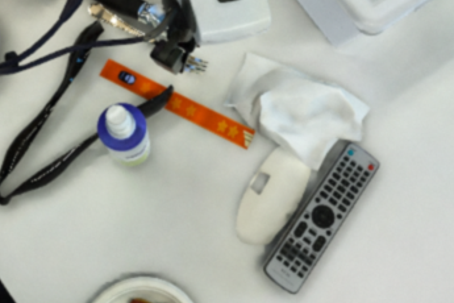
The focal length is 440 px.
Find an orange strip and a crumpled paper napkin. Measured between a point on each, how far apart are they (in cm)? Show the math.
Orange strip: at (211, 120), depth ≈ 59.4 cm
Crumpled paper napkin: at (321, 119), depth ≈ 59.1 cm
Offset across the image ≈ 14.7 cm
Depth offset = 59.4 − 59.1 = 0.3 cm
Total distance = √(offset across the image² + depth offset²) = √(14.7² + 0.3²) = 14.7 cm
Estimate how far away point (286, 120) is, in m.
0.584
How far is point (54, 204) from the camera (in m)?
0.565
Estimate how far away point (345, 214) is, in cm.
55.7
